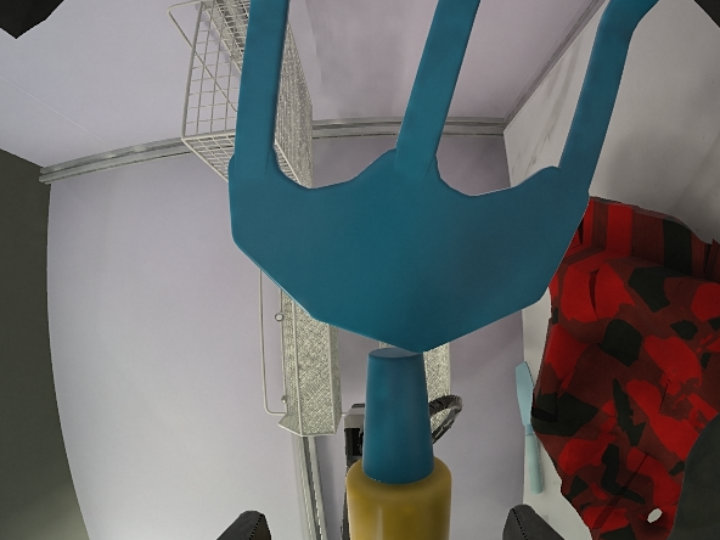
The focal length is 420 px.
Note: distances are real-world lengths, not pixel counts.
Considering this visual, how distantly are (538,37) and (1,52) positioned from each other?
681mm

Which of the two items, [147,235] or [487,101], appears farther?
[147,235]

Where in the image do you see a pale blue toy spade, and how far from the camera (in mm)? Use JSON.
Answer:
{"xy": [536, 485], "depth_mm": 523}

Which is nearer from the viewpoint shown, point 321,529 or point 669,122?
point 669,122

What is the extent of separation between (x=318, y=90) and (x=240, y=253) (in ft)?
1.015

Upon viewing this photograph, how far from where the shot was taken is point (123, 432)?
69.3cm

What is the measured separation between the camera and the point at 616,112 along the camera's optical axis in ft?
1.070

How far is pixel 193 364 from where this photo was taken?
27.66 inches

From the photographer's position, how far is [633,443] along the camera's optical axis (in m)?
0.248

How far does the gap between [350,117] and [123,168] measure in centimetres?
46.6

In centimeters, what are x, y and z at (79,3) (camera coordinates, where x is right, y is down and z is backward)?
(-30.0, -28.8, -31.0)

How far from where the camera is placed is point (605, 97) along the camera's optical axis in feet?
0.221

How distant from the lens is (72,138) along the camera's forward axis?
0.616 metres

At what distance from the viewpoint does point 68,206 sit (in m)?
0.731

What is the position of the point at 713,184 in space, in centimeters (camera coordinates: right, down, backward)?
(24.4, -6.5, -21.2)

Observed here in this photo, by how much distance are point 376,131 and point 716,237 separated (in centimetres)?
57.8

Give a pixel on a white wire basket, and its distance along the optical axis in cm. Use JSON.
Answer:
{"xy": [195, 150], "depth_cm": 33.5}

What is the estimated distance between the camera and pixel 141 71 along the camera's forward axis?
0.472 m

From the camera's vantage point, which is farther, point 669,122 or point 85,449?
point 85,449
